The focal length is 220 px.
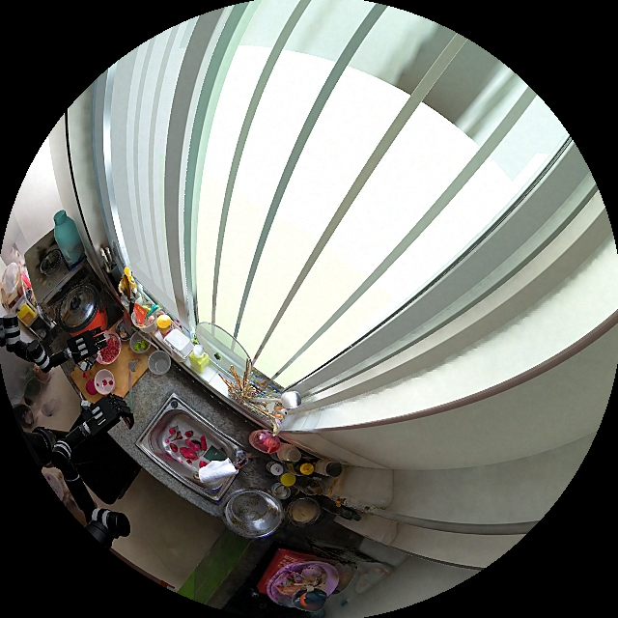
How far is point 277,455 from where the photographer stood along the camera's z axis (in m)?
0.759

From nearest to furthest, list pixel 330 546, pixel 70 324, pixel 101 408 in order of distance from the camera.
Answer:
1. pixel 101 408
2. pixel 70 324
3. pixel 330 546

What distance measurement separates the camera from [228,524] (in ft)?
1.768

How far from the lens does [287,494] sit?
75.3 centimetres

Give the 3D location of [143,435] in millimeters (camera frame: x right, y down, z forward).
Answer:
(-774, 594, 675)

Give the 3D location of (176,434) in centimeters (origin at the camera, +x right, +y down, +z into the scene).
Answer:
(-71.3, 67.1, 87.0)

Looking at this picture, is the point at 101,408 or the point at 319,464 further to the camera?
the point at 319,464

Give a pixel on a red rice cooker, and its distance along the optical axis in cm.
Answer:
(101, 321), 73.9 cm

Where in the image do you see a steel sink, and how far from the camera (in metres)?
(168, 418), 0.864 metres

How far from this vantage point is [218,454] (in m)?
0.900

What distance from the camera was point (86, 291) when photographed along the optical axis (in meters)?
0.670

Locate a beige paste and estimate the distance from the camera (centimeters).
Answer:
[301, 505], 75.2 centimeters

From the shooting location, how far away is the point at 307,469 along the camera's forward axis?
712 millimetres

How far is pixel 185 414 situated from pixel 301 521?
82.6 cm

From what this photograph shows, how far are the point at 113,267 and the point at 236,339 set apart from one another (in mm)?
713

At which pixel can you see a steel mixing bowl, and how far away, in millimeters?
(249, 509), 684 millimeters

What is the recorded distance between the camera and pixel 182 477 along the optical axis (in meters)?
0.658

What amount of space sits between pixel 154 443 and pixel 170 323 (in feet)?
2.107

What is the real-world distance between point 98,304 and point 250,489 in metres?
1.107

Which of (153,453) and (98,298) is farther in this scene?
(98,298)

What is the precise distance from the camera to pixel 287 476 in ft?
2.519
